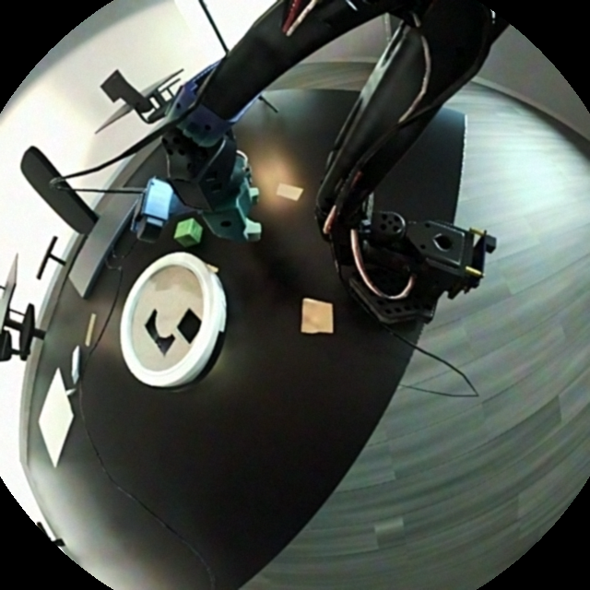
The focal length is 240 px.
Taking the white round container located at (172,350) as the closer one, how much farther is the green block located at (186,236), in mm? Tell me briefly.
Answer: About 54 millimeters.
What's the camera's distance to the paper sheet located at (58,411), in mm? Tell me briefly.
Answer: Maybe 317 millimeters.
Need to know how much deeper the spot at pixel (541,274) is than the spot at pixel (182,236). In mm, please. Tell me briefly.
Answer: About 450 millimeters.
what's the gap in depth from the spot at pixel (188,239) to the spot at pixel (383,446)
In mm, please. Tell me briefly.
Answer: Looks like 442 millimeters.
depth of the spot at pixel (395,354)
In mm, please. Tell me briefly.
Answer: Somewhere near 217 millimeters.
